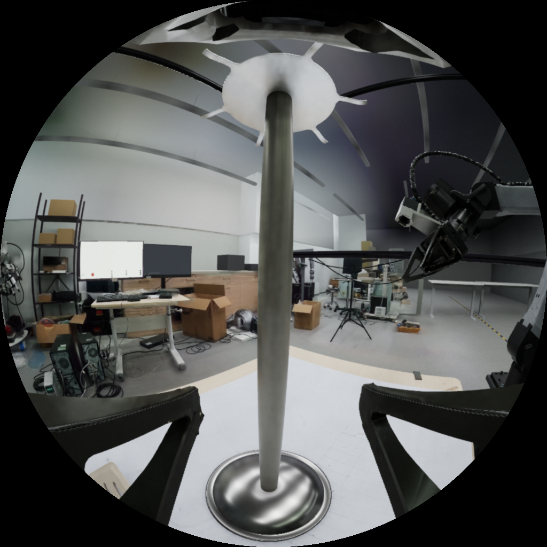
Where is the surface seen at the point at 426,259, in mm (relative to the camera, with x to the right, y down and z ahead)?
(224, -20, 212)

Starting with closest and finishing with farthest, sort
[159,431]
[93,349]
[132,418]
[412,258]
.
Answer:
[132,418]
[159,431]
[412,258]
[93,349]

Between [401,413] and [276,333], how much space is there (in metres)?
0.072

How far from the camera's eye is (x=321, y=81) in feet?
0.253

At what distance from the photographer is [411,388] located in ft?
0.956

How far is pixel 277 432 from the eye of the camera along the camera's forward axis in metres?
0.101

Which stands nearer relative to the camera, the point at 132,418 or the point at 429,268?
the point at 132,418

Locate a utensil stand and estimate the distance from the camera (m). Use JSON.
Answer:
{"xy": [279, 101], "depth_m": 0.090}

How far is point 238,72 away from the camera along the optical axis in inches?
2.82

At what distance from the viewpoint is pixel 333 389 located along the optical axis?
347mm

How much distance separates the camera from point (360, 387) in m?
0.341

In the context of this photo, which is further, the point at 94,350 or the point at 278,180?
the point at 94,350

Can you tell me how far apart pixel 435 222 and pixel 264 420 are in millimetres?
363

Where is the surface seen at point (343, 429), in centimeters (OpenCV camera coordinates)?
(11.6, 25.8, 22.2)

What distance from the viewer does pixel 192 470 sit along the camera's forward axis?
0.132m

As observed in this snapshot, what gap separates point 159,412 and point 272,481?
0.181 m

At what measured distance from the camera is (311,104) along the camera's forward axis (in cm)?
10.1

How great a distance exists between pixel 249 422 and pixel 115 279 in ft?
5.245
